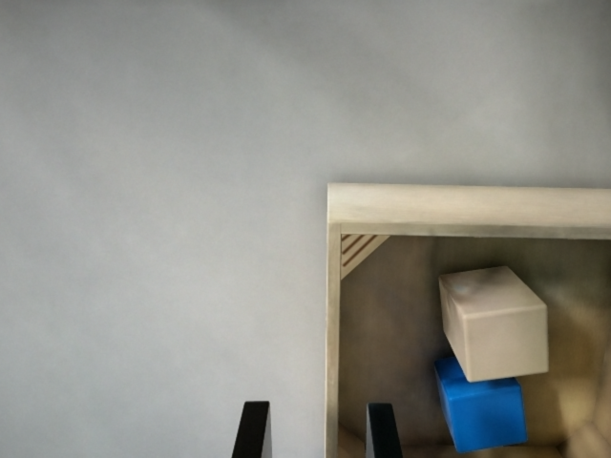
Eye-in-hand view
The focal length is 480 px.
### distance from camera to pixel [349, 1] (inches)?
7.1 in

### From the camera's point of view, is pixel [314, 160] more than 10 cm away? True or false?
true

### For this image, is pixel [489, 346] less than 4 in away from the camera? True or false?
false

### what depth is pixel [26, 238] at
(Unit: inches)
8.4 in

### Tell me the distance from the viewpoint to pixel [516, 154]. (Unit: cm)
19.3 cm

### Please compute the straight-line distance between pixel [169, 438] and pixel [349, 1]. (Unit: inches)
8.5 in

